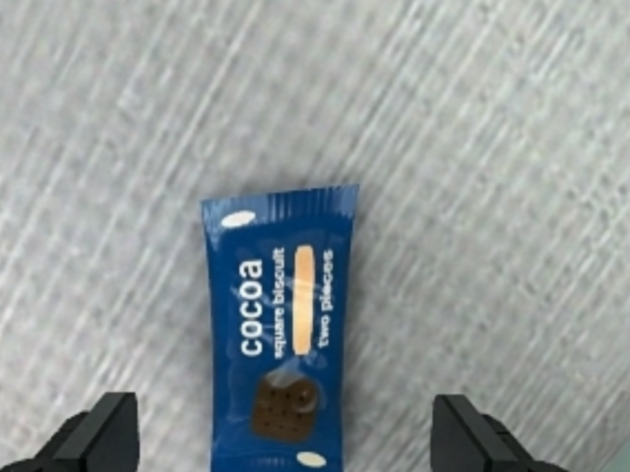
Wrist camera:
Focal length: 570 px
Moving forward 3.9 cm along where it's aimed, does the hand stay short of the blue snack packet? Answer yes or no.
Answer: Yes.
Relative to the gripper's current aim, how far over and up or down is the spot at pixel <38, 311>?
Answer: Left 9.5 cm; up 1.2 cm.
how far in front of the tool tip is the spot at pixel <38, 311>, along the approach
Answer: 7.7 cm.
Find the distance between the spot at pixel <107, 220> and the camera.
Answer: 21.3 cm.
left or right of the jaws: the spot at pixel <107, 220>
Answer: Left.
